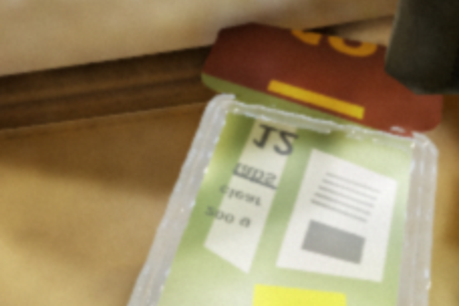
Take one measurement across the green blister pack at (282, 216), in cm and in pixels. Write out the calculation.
Physical size ≈ 8.8 cm
Edges: (177, 182), (430, 265)
Size in pixels = √((430 - 177)² + (265 - 182)²) = 266 px
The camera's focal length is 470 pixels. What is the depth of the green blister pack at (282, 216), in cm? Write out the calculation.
Depth = focal length × physical size / size in pixels = 470 × 8.8 / 266 = 15.5 cm
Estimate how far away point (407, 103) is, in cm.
18.1
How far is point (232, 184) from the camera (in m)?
0.165
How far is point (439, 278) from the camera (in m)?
0.178
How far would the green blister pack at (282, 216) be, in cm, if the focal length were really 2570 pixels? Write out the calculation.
Depth = focal length × physical size / size in pixels = 2570 × 8.8 / 266 = 85.0 cm
